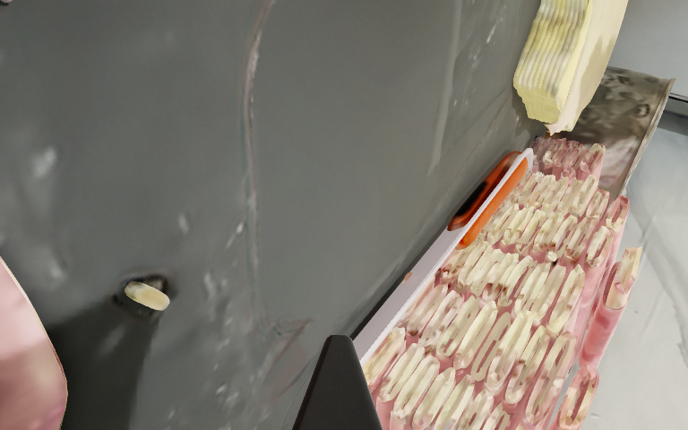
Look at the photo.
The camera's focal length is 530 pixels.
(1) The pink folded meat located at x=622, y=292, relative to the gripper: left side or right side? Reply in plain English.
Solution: With respect to the fingers, the pink folded meat located at x=622, y=292 is located on the right.
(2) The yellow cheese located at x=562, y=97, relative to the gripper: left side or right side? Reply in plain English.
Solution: With respect to the fingers, the yellow cheese located at x=562, y=97 is located on the right.
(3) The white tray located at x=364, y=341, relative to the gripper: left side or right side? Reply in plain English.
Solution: With respect to the fingers, the white tray located at x=364, y=341 is located on the right.
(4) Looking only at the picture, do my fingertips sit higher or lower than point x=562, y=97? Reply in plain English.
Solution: The fingertips are lower in the picture.
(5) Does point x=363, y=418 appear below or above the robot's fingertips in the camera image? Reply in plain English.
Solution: In the camera image, point x=363, y=418 is below the robot's fingertips.
